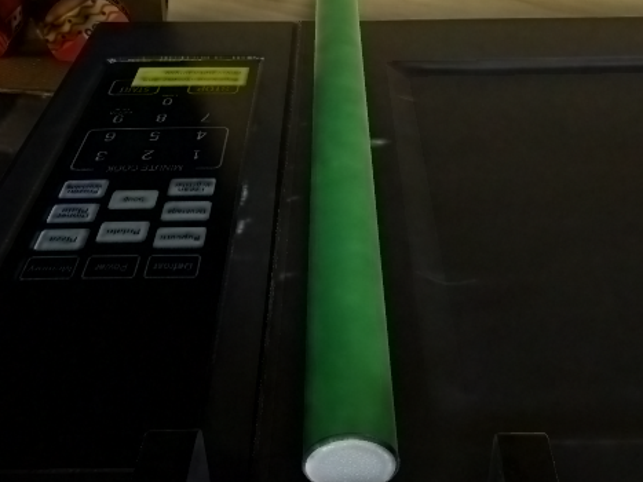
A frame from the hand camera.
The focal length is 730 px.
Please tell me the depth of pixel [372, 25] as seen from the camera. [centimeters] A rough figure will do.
29 centimeters

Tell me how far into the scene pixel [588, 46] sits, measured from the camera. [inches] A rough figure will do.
11 inches

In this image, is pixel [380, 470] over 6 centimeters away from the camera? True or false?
true

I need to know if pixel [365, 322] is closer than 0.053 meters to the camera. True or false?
false

